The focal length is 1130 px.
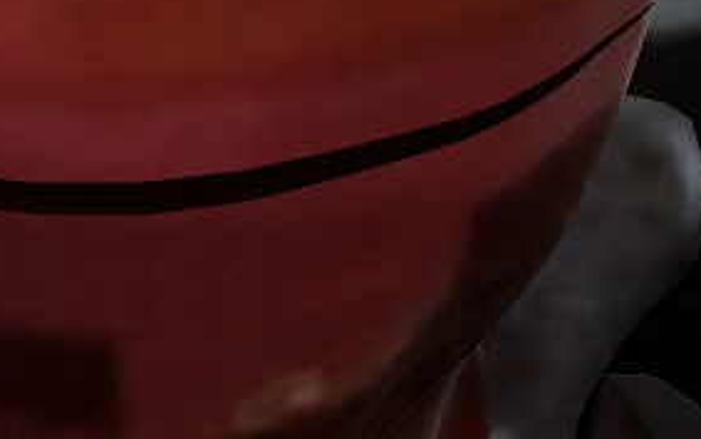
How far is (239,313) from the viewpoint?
0.213ft

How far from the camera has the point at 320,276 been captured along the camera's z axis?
6.6 cm

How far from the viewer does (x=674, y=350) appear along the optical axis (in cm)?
13.0

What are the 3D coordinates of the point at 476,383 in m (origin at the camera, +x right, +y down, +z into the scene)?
(0.013, 0.017, 0.119)

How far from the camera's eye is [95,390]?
2.60 inches

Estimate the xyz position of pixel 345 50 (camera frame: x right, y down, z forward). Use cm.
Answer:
(0.0, -0.8, 5.7)

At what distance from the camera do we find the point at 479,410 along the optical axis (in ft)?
0.386

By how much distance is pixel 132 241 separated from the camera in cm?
6.0

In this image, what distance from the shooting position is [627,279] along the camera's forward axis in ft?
0.450

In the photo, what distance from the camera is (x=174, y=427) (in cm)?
6.9

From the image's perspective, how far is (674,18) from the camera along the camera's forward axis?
0.170 meters

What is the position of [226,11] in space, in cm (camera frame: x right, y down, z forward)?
(-0.6, -1.0, 5.4)
